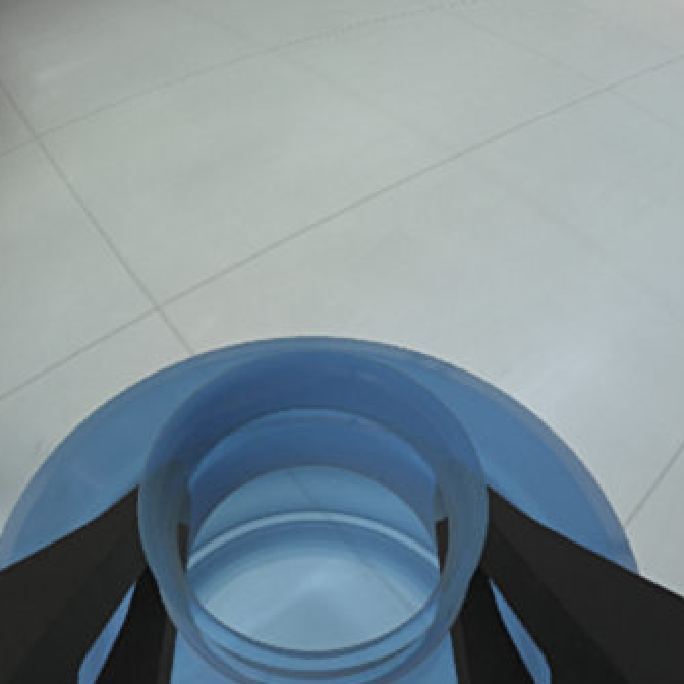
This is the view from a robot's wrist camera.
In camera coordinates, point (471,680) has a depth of 9 centimetres.
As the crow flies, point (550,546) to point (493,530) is 1 centimetre.
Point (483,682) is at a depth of 9 centimetres.
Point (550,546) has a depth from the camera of 7 centimetres.
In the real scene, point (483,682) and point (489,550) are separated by 3 centimetres, point to point.
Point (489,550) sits 8 centimetres from the camera.
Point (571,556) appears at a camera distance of 7 centimetres.
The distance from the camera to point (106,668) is 9 centimetres.
